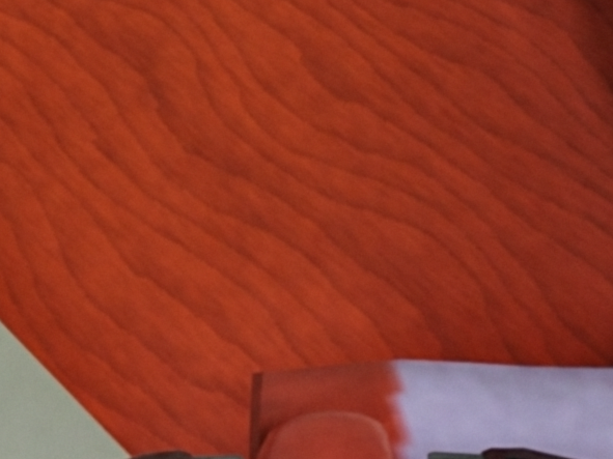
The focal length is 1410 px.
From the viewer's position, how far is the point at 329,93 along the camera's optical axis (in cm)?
22.2

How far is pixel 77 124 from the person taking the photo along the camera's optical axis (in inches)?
9.11

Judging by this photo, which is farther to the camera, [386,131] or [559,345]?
[386,131]

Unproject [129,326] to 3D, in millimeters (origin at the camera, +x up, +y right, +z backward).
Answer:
(-15, -27, -212)

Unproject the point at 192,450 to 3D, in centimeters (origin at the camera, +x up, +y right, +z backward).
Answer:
(-3.1, -1.6, -20.0)

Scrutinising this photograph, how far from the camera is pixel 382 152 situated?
214 mm

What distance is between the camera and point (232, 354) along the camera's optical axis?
0.205 metres

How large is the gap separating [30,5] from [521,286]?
10.3 cm

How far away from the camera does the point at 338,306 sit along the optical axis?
205 millimetres

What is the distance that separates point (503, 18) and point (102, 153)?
6.7 cm

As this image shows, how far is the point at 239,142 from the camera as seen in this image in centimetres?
22.2

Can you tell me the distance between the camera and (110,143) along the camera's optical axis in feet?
0.748

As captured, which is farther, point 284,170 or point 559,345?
point 284,170

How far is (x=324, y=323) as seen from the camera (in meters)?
0.204

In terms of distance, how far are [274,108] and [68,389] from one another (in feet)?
0.177

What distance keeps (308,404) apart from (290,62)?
4.15 inches

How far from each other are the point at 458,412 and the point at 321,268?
76 mm

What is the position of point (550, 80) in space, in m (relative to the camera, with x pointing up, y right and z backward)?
(0.022, 0.036, -0.213)

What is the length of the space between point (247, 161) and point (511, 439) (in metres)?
0.094

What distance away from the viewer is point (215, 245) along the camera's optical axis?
0.703ft
